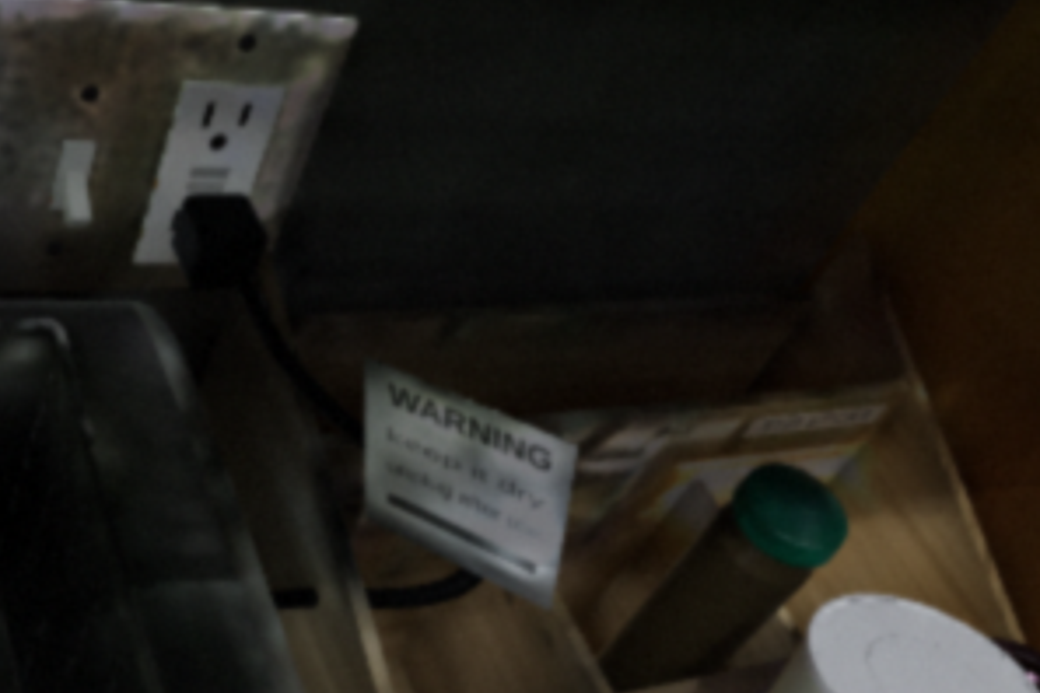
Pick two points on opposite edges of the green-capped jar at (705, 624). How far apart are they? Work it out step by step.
Actual span ≈ 3.7 cm
Edge pixels: (657, 584), (738, 651)
Apparent span = sqrt((738 - 657)^2 + (651 - 584)^2) = 105 px
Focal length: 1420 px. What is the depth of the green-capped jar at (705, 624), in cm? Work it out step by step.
Distance from the camera = focal length * actual span / apparent span = 1420 * 3.7 / 105 = 50.0 cm
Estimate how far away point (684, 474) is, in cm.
57.1
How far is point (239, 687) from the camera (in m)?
0.327
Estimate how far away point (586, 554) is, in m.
0.597
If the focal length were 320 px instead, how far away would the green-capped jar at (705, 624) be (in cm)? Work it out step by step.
Distance from the camera = focal length * actual span / apparent span = 320 * 3.7 / 105 = 11.3 cm
